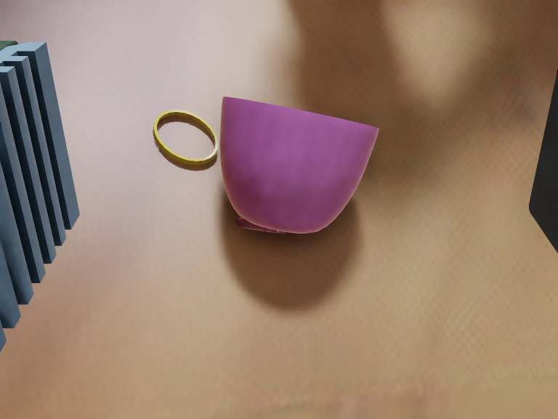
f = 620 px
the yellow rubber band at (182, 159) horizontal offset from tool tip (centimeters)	2.8 to the left
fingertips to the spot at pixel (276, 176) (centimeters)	5.3
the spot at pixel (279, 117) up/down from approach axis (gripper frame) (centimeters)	1.6 down
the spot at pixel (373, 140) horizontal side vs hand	right
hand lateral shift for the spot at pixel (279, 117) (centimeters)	0.3 to the left
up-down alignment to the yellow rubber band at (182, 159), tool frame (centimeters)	3.7 down
